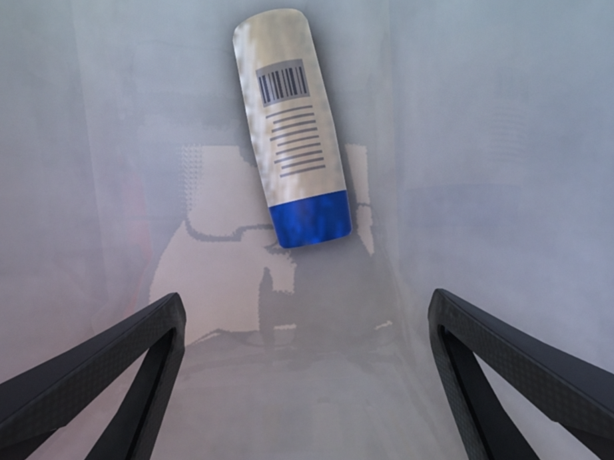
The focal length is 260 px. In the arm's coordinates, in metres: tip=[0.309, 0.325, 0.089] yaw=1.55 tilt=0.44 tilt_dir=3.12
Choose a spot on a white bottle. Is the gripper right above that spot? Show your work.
White bottle: pixel (282, 86)
Where the gripper would land: (303, 254)
Offset right in the picture: about -0.011 m
Offset up in the picture: about 0.113 m
Picture right, in the arm's axes = (cos(yaw), sin(yaw)) = (cos(1.55), sin(1.55)) = (0.021, 1.000)
Picture up, in the arm's axes = (-sin(yaw), cos(yaw)) = (-1.000, 0.021)
Move = offset right * picture right + offset up * picture up = -0.011 * (0.021, 1.000) + 0.113 * (-1.000, 0.021) = (-0.113, -0.009) m
New position = tip + move = (0.309, 0.325) + (-0.113, -0.009) = (0.196, 0.316) m
Distance to move = sqrt((-0.113)^2 + (-0.009)^2) = 0.113 m
Lined up (within 0.02 m)? 0.113 >= 0.02, so no
